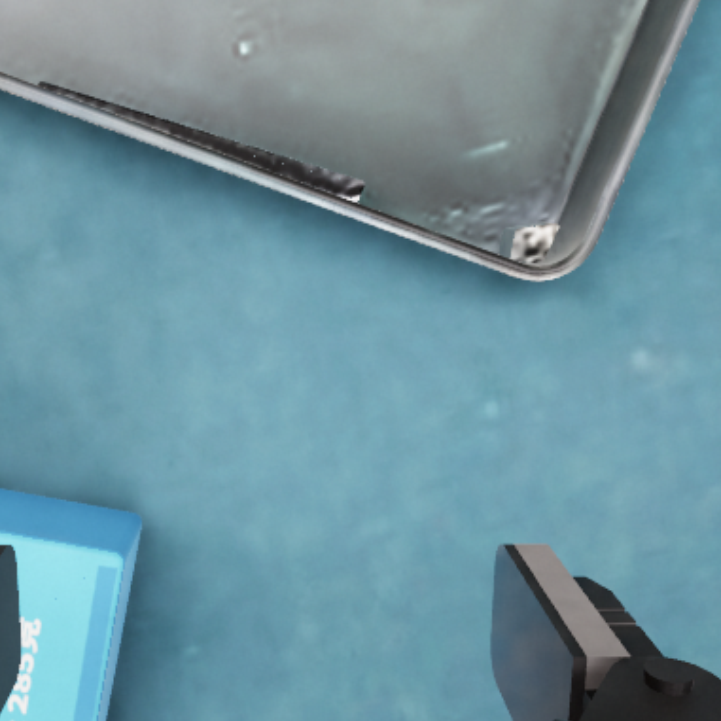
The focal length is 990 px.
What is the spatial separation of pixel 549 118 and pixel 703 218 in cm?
7.2

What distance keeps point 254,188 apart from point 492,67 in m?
0.098

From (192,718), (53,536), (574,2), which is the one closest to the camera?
(53,536)

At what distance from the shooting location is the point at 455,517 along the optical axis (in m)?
0.400

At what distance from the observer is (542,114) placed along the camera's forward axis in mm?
377

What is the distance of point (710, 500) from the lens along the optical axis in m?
0.410

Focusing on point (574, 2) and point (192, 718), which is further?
point (192, 718)

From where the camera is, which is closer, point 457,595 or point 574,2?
point 574,2

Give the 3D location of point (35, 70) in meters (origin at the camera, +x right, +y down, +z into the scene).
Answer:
(-0.119, -0.106, 0.355)

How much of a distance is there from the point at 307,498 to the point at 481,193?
0.446ft

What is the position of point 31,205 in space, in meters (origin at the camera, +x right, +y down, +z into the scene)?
(-0.125, -0.059, 0.367)

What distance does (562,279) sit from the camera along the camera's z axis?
1.282 feet

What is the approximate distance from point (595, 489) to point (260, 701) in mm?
161

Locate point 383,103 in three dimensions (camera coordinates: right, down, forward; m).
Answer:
(0.008, -0.095, 0.370)

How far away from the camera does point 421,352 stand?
0.389m

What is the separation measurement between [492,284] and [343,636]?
0.505 feet

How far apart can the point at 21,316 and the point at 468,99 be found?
188 millimetres

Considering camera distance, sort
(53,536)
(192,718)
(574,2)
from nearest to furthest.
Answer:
(53,536) → (574,2) → (192,718)

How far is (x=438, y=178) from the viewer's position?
1.235ft

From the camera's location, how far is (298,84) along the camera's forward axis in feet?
1.201

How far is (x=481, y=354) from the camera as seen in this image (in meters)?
0.392

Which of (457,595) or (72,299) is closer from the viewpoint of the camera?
(72,299)

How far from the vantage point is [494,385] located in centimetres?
39.4
